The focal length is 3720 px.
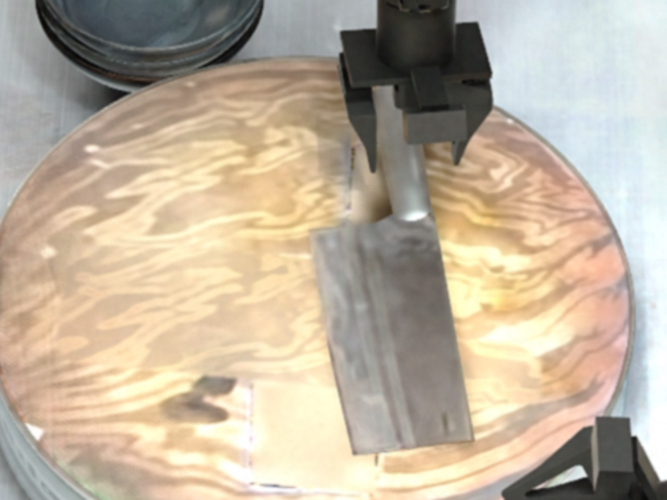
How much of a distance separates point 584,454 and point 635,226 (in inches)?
18.18

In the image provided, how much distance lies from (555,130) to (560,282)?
9.05 inches

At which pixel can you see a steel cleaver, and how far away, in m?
(400, 320), 2.703 m

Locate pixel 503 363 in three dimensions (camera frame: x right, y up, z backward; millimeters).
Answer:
(123, -82, -2690)

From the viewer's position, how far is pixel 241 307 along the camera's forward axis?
2.72m

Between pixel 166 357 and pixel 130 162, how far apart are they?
18.7cm

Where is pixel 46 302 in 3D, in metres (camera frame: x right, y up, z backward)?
(-0.209, -0.038, -2.714)

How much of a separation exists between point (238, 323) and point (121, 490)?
0.558 feet

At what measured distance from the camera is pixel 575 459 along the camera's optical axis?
245.0cm

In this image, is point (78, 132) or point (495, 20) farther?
point (495, 20)

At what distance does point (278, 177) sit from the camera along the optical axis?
9.168ft

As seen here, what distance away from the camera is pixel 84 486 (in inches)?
102.86

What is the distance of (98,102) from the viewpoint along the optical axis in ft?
9.65

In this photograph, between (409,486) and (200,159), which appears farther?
(200,159)

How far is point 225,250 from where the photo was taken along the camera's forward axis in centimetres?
274.9

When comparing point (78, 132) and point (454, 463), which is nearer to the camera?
point (454, 463)

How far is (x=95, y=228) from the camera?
275.9 cm

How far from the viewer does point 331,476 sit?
2.62m
